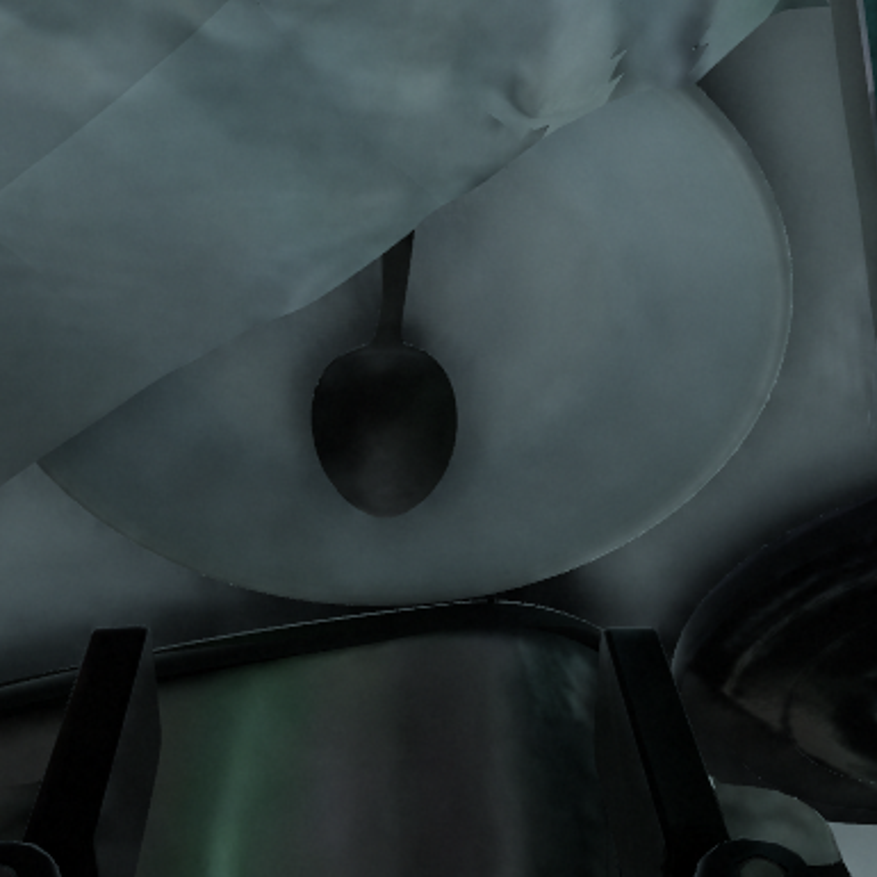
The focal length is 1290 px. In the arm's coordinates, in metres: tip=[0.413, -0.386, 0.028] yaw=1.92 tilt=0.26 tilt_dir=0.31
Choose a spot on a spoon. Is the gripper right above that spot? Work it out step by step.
Spoon: at (381, 408)
Going straight down, the gripper lands at: (380, 218)
Offset right in the picture ≈ 0.000 m
Offset up in the picture ≈ -0.063 m
Picture right, in the arm's axes = (cos(yaw), sin(yaw)) = (cos(1.92), sin(1.92)) = (-0.342, 0.940)
Picture up, in the arm's axes = (-sin(yaw), cos(yaw)) = (-0.940, -0.342)
Move = offset right · picture right + offset up · picture up = 0.000 · (-0.342, 0.940) + (-0.063) · (-0.940, -0.342) = (0.059, 0.022) m
New position = tip + move = (0.413, -0.386) + (0.059, 0.022) = (0.472, -0.364) m
Length of the move = √(0.059² + 0.022²) = 0.063 m
Lined up (within 0.02 m)? 0.063 ≥ 0.02, so no
